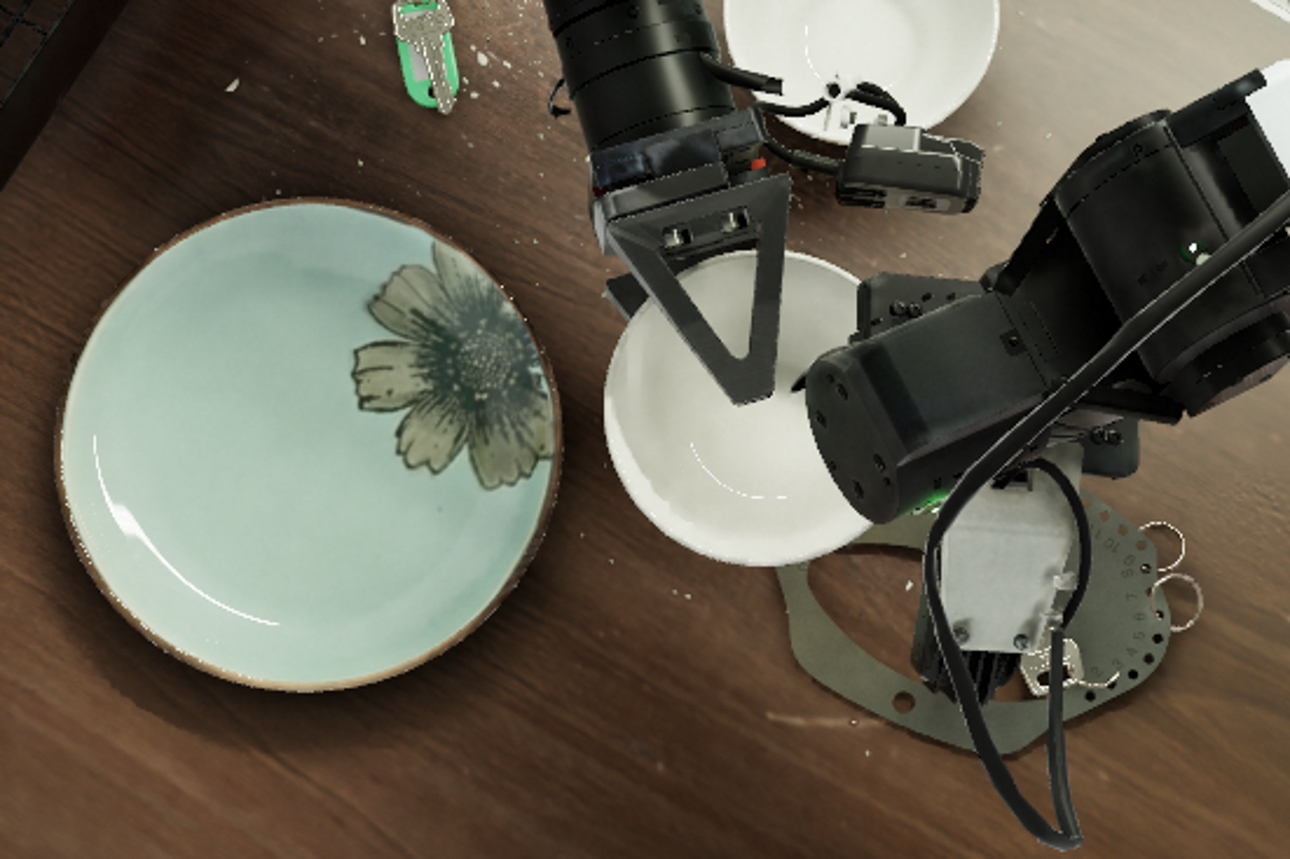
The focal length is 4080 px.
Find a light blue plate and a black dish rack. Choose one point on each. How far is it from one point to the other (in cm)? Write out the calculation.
Light blue plate: pixel (239, 492), depth ≈ 162.6 cm
Black dish rack: pixel (24, 94), depth ≈ 159.7 cm
Gap in the image plane ≈ 17.5 cm
Depth gap = 162.6 − 159.7 = 2.9 cm
Total distance = √(gap in the image plane² + depth gap²) = √(17.5² + 2.9²) = 17.7 cm
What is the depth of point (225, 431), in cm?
163.1
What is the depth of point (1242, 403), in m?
1.66
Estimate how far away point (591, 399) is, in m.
1.65
